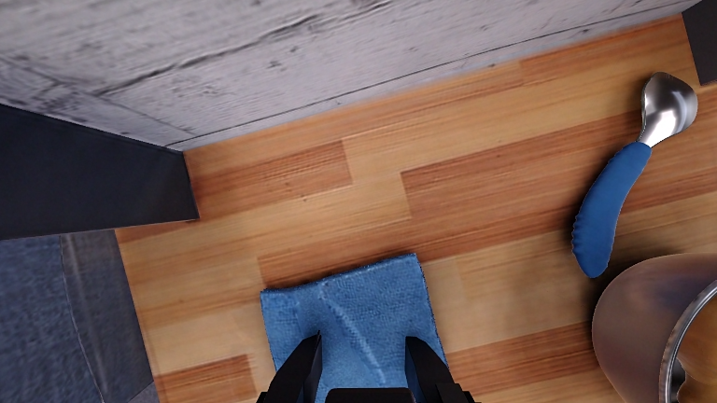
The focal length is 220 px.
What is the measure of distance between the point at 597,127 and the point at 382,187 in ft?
0.458

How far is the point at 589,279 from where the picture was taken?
0.446 feet

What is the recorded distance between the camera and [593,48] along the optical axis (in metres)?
0.135

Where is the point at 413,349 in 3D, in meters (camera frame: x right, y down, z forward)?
(0.030, 0.081, 0.118)

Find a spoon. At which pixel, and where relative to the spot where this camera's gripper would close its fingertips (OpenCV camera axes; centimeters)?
(671, 101), offset (17.2, -14.7, -1.2)

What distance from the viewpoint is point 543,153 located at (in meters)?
0.136

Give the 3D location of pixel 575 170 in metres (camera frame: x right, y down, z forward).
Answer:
(0.136, -0.020, 0.136)

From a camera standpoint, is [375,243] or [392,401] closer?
[392,401]

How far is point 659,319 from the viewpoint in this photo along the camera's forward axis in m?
0.100

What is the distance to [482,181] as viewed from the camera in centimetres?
13.8

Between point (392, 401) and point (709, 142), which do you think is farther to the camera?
point (709, 142)

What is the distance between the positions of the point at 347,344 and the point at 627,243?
0.607 ft

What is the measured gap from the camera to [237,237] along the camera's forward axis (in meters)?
0.143

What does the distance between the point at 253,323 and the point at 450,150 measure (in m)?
0.171

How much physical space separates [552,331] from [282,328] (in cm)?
17.0

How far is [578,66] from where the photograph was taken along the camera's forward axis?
0.135 metres

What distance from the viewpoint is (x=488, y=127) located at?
0.137m
